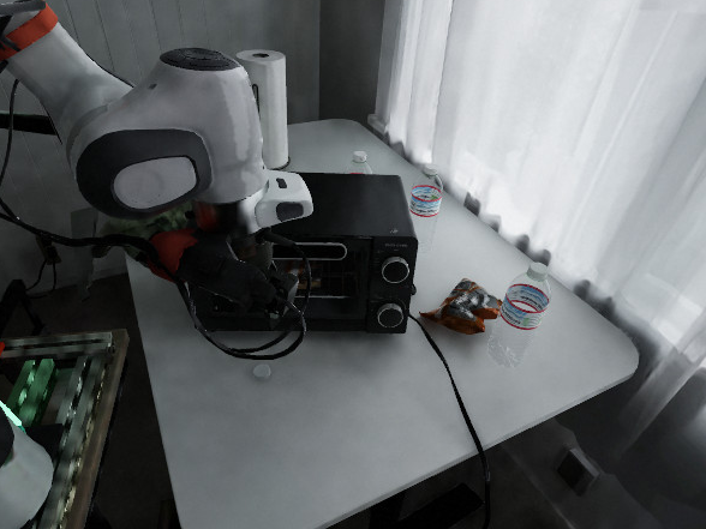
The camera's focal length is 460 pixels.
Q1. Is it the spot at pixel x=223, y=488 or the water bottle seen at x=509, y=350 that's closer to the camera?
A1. the spot at pixel x=223, y=488

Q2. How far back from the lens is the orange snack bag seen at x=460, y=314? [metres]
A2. 0.80 meters

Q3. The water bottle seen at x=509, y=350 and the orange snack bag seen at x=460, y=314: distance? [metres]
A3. 0.10 meters

